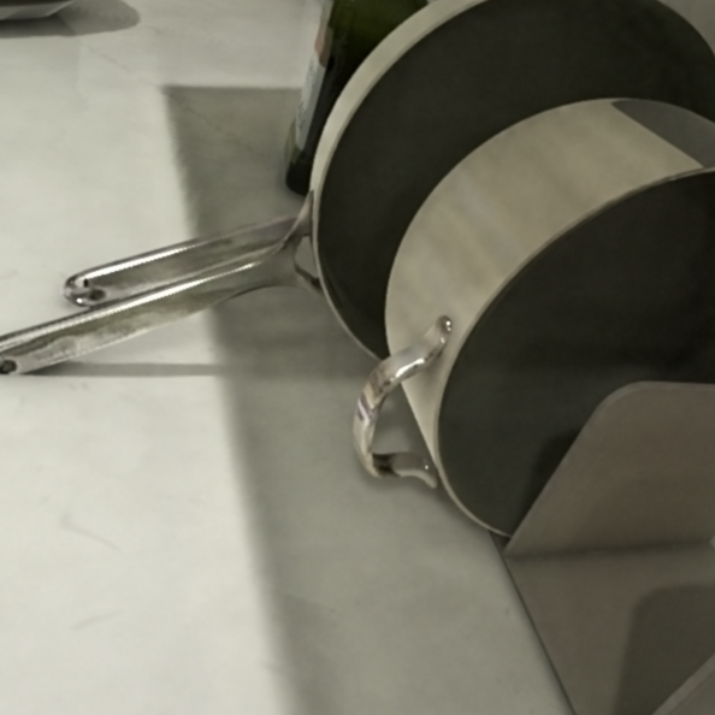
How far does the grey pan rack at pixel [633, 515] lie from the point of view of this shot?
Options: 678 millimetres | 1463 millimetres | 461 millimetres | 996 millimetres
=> 461 millimetres
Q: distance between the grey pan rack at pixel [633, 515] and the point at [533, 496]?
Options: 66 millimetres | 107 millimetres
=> 66 millimetres
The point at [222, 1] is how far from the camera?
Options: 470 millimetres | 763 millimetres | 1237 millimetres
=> 1237 millimetres
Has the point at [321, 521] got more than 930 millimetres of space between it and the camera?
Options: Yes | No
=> No
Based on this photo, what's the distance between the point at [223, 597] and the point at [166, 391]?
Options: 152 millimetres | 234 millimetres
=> 152 millimetres
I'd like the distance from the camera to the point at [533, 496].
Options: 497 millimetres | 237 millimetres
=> 497 millimetres
